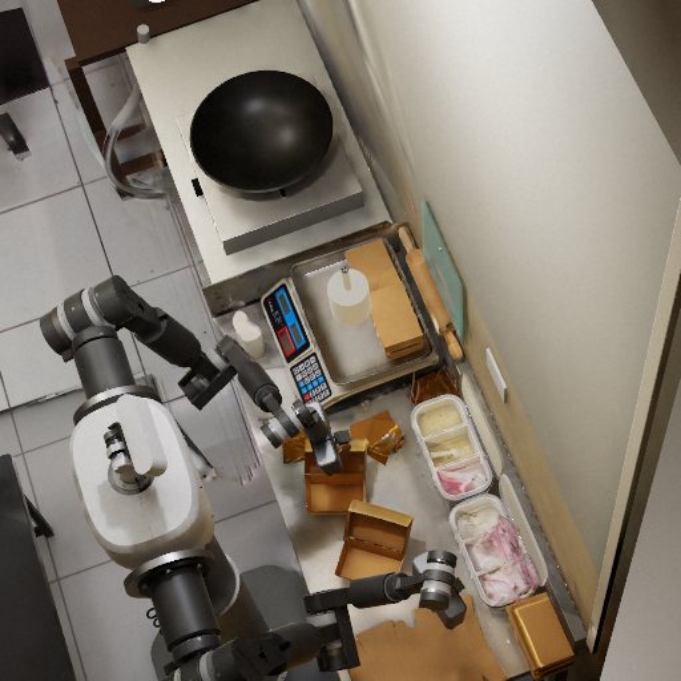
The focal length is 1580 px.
Q: How far off is the teal rectangular sheet @ (436, 257) from whoever took this picture? Round it. Answer in a sentence.
A: The estimated depth of the teal rectangular sheet @ (436, 257) from the camera is 3.5 m.
Q: quick q: point (249, 377) under 5.7 m from the cam?
A: yep
Q: Check which of point (519, 675) and the wok @ (272, 111) is farther from the camera. Answer in a sentence.
A: Out of point (519, 675) and the wok @ (272, 111), the one further from the camera is the wok @ (272, 111).
Q: Pick the nearer of point (342, 552) and point (297, 644). Answer in a sentence.
A: Comparing point (342, 552) with point (297, 644), the nearer to the camera is point (297, 644).
Q: I want to know how far the teal rectangular sheet @ (436, 257) is from the wok @ (272, 111). Round it. Answer in a sentence.
A: The 3D distance between the teal rectangular sheet @ (436, 257) and the wok @ (272, 111) comes to 0.8 m.
